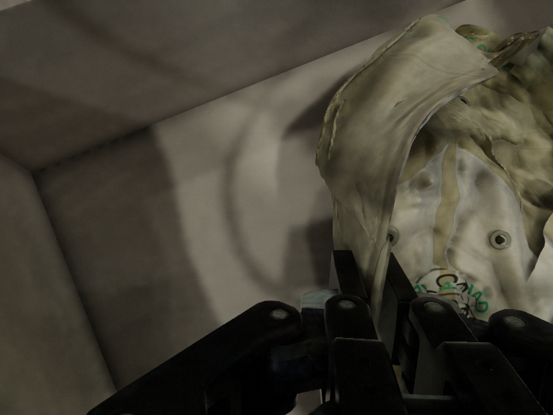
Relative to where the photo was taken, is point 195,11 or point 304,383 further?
point 195,11

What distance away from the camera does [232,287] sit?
23.6 cm

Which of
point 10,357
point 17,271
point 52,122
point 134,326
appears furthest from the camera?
point 134,326

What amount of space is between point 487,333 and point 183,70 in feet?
0.54

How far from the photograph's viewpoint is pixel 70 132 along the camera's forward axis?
221 millimetres

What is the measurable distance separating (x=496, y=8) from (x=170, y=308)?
0.26m

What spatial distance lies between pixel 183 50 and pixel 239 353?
14.3 centimetres

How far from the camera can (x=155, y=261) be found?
0.24m

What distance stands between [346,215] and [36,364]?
0.395 ft

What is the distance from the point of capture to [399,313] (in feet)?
0.44

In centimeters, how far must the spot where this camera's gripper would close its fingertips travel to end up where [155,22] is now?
12.1

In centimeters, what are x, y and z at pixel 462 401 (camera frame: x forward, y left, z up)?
(9.0, -3.6, -3.7)

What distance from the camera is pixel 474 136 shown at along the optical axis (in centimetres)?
22.9

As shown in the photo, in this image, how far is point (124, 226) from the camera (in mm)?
238

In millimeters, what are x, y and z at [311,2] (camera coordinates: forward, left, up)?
(211, -16, 93)

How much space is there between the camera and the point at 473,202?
21.8 cm

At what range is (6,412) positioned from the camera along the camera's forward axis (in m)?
0.13

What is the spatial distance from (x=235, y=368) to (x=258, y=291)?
0.444 ft

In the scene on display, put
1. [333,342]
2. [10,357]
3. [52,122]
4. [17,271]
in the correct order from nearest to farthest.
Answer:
1. [333,342]
2. [10,357]
3. [17,271]
4. [52,122]

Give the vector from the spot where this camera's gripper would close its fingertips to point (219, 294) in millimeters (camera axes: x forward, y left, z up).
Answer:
(64, 59, -19)

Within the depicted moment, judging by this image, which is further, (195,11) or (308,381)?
(195,11)

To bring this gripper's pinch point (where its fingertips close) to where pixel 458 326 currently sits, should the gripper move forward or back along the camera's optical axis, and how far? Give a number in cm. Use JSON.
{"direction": "back", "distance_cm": 5.5}

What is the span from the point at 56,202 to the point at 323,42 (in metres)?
0.17

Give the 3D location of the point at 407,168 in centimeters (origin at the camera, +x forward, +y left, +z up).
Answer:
(18.2, -5.1, 1.5)

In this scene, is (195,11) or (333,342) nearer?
(333,342)

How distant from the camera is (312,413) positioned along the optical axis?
90 millimetres

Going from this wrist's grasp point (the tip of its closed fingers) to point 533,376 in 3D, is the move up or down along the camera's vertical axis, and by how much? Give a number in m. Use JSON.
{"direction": "down", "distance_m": 0.019}
